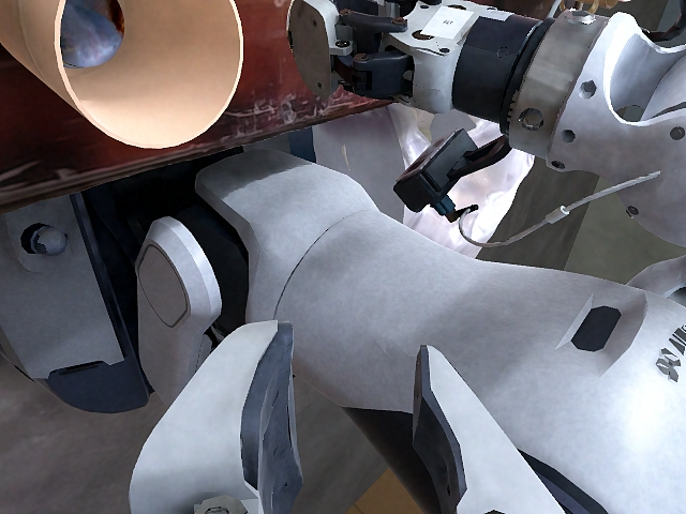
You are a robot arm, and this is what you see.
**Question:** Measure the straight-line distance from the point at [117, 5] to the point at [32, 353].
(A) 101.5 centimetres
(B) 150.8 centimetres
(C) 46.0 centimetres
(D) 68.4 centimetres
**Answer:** (D) 68.4 centimetres

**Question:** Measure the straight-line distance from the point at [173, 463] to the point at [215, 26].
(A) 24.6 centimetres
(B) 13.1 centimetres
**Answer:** (A) 24.6 centimetres

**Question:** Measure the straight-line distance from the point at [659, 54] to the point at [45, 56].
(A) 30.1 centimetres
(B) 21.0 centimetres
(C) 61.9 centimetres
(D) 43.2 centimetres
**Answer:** (A) 30.1 centimetres

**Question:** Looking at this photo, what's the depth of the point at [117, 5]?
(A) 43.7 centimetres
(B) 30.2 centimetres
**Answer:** (B) 30.2 centimetres

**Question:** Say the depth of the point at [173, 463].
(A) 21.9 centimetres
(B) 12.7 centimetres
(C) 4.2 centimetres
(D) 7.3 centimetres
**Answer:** (D) 7.3 centimetres

